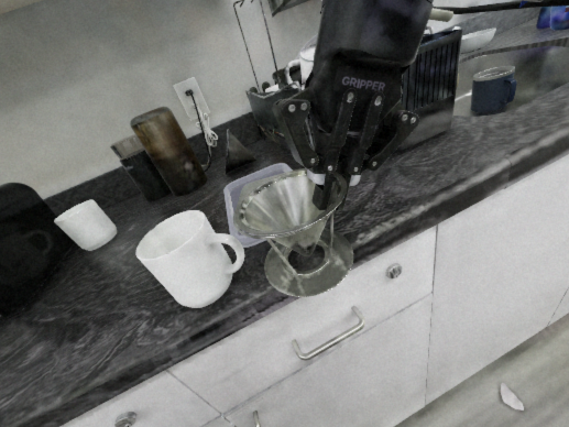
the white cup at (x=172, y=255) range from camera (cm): 19.9
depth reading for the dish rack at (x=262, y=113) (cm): 59.0
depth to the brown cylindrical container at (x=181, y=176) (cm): 51.3
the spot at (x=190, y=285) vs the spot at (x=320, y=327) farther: spot at (x=320, y=327)
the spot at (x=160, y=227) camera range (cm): 25.2
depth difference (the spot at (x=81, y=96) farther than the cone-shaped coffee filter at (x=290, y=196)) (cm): 27.4
